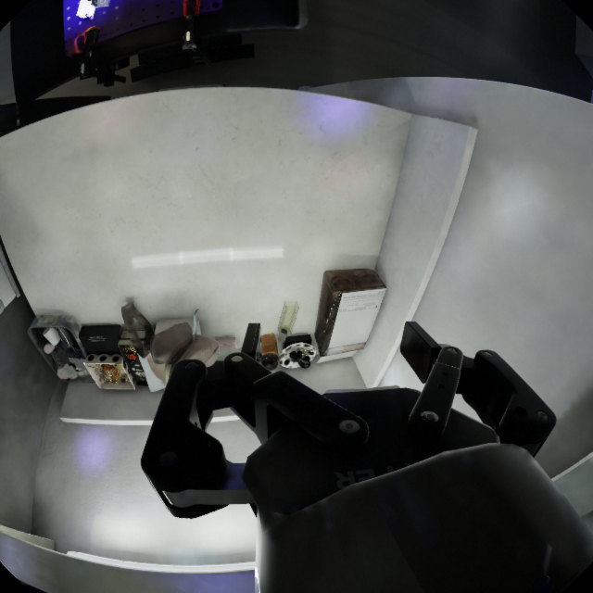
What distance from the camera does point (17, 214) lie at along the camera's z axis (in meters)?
0.310

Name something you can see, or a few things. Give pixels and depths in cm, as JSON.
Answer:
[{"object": "gray cloth bag", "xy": [189, 347], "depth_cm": 47.3}, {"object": "translucent plastic bin", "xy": [51, 321], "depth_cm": 44.3}, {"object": "dark brown box", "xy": [372, 275], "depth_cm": 57.7}, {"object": "black jewelry box", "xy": [136, 378], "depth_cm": 59.6}, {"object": "white printed paper", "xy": [348, 332], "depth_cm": 61.3}]

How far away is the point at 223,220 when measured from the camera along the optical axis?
45.4 cm

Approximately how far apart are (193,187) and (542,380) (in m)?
0.576

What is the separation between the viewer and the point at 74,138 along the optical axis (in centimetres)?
28.4

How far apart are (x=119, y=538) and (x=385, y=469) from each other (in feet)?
2.108

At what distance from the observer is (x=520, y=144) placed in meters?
0.224

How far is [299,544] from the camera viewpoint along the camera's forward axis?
0.032 meters

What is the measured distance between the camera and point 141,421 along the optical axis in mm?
530

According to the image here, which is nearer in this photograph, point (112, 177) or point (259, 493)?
point (259, 493)

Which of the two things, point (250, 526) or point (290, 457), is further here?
point (250, 526)

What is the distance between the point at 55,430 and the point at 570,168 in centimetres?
109.1

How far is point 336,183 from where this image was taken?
458 millimetres

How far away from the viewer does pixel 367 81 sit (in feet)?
1.722

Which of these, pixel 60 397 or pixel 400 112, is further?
pixel 60 397

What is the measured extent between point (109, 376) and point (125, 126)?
0.555m

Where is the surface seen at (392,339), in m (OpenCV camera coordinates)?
(0.203, 0.091, 0.553)

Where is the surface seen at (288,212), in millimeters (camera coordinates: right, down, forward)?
(-14, -150, 475)
